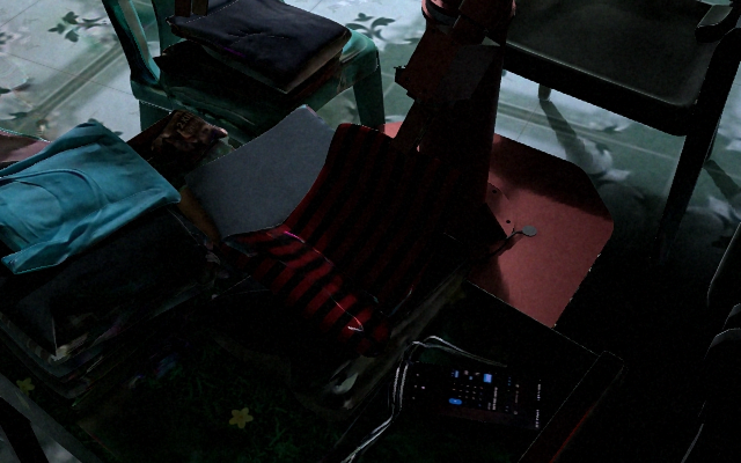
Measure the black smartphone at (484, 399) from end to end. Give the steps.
Physical size: about 16.8 cm
Edges: (406, 387), (545, 409)
Size in pixels = sqrt((545 - 406)^2 + (409 - 387)^2) = 141 px
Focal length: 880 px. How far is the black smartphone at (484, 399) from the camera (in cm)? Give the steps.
Depth = focal length * physical size / size in pixels = 880 * 16.8 / 141 = 104.9 cm
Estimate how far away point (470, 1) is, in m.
0.957
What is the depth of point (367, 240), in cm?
109.4
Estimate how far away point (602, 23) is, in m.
1.835
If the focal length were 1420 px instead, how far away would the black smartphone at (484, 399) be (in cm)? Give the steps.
Depth = focal length * physical size / size in pixels = 1420 * 16.8 / 141 = 169.2 cm
